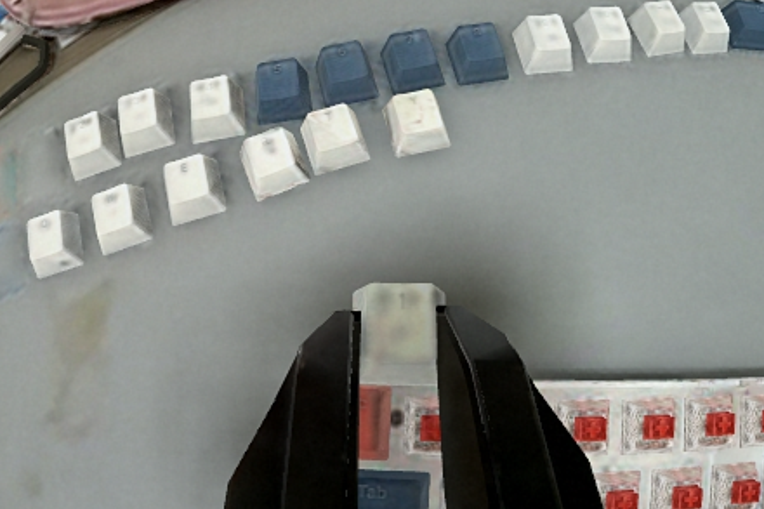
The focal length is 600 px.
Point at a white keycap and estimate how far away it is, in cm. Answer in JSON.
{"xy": [335, 136], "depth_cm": 17.9}
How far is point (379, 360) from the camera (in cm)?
10.6
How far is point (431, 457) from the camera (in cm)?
14.5
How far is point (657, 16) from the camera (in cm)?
19.0
